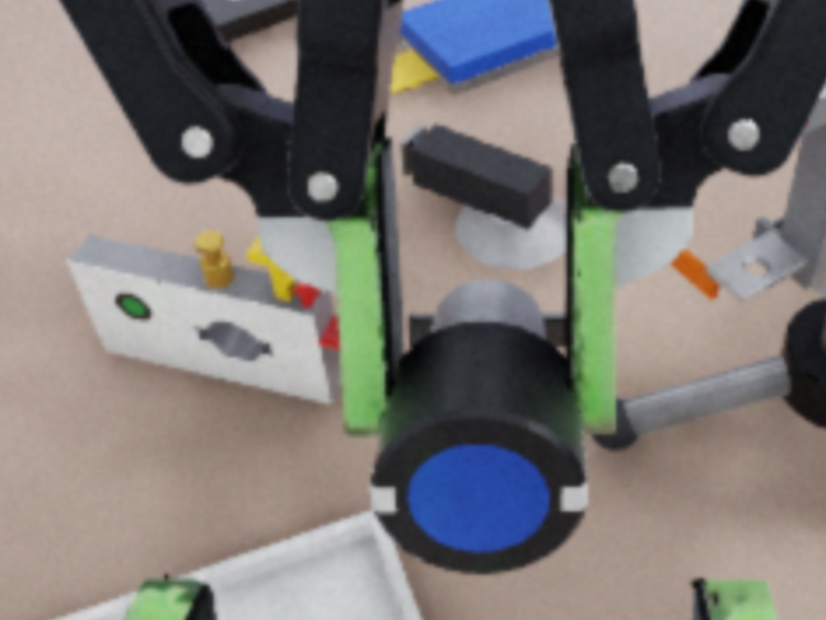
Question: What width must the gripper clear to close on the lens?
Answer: 32 mm, roughly.

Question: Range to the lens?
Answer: Depth: 163 mm.

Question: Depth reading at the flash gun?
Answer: It's about 483 mm away.

